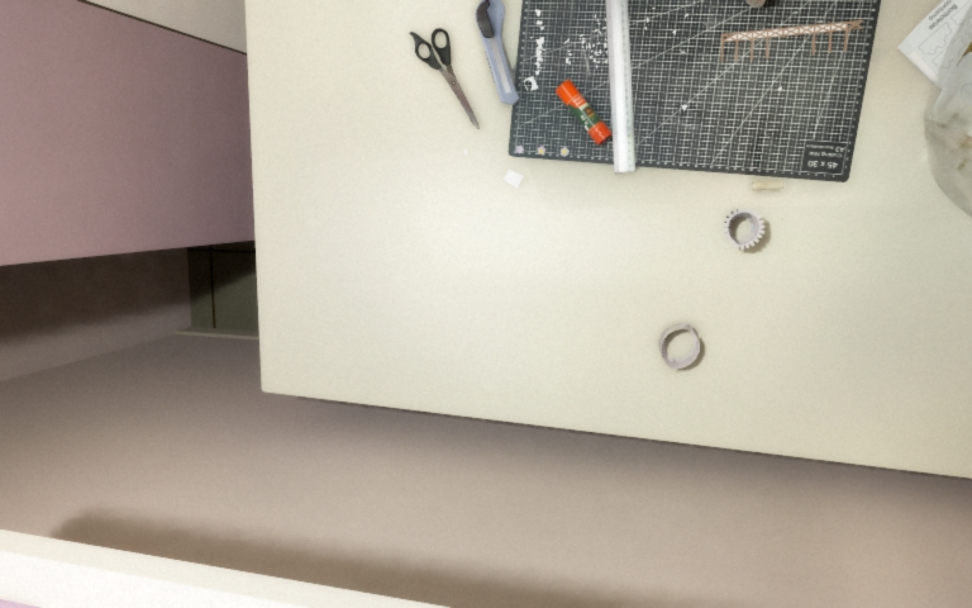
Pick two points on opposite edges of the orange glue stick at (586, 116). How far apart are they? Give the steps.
Real size ≈ 7.3 cm
Edge pixels: (572, 98), (605, 140)
Size in pixels = √((605 − 572)² + (140 − 98)²) = 53 px
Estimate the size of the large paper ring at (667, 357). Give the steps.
Real size ≈ 5.8 cm
Edge pixels: (673, 325), (687, 366)
Size in pixels = √((687 − 673)² + (366 − 325)²) = 43 px
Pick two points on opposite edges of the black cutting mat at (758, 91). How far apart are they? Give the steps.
Real size ≈ 28.7 cm
Edge pixels: (631, 91), (864, 91)
Size in pixels = 864 − 631 = 233 px
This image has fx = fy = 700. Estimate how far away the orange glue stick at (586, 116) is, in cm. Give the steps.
Depth = focal length × real size ÷ size in pixels = 700 × 7.3 ÷ 53 = 96.4 cm
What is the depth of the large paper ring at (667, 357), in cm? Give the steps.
Depth = focal length × real size ÷ size in pixels = 700 × 5.8 ÷ 43 = 94.4 cm
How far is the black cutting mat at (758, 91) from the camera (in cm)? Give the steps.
Depth = focal length × real size ÷ size in pixels = 700 × 28.7 ÷ 233 = 86.2 cm
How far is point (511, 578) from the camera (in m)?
0.746
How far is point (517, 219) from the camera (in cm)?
102.4
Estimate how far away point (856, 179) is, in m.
0.896
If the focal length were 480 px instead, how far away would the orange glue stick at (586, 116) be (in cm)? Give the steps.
Depth = focal length × real size ÷ size in pixels = 480 × 7.3 ÷ 53 = 66.1 cm
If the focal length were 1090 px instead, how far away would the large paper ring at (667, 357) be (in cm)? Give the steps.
Depth = focal length × real size ÷ size in pixels = 1090 × 5.8 ÷ 43 = 147.0 cm
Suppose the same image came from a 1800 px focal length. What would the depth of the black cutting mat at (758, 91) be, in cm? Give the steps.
Depth = focal length × real size ÷ size in pixels = 1800 × 28.7 ÷ 233 = 221.7 cm
